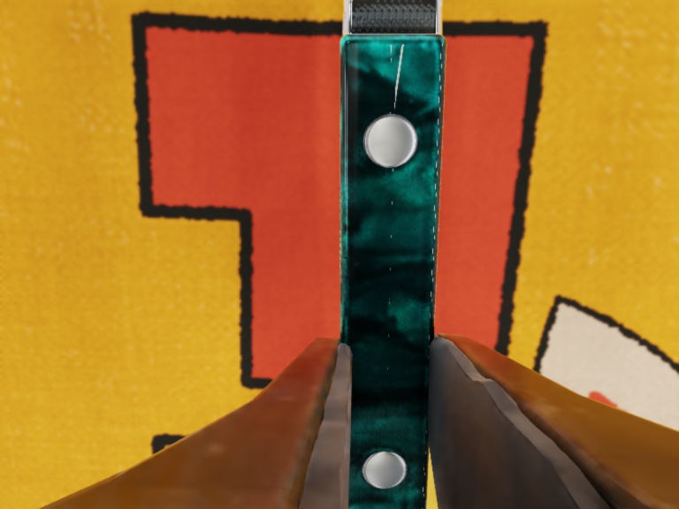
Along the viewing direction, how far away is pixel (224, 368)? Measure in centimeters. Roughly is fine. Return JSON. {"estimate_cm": 15}
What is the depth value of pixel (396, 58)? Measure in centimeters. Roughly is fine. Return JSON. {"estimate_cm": 9}
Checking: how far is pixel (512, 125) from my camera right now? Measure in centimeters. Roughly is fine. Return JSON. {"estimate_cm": 13}
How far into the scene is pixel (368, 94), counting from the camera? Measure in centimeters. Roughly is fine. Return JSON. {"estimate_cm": 9}
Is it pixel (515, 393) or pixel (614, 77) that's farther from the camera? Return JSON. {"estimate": "pixel (614, 77)"}
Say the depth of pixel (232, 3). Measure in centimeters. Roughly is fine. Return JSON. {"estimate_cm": 13}
